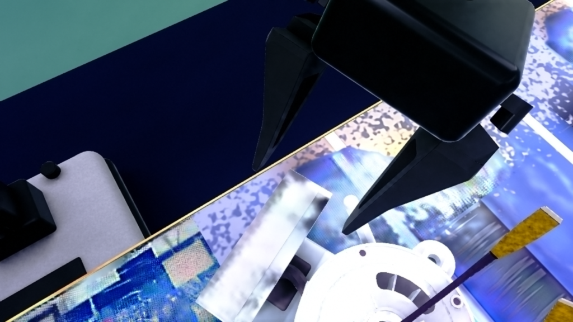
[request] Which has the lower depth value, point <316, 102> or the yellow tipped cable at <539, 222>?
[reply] The yellow tipped cable at <539, 222>
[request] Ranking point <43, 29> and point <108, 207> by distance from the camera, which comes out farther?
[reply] Point <43, 29>
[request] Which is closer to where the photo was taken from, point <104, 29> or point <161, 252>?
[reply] Point <161, 252>
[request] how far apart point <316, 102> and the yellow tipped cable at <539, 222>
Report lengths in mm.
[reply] 1172 millimetres
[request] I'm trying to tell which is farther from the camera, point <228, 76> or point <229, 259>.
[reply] Point <228, 76>
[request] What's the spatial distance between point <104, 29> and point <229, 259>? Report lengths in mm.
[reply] 1552 millimetres
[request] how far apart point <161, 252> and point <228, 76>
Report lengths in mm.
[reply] 1105 millimetres
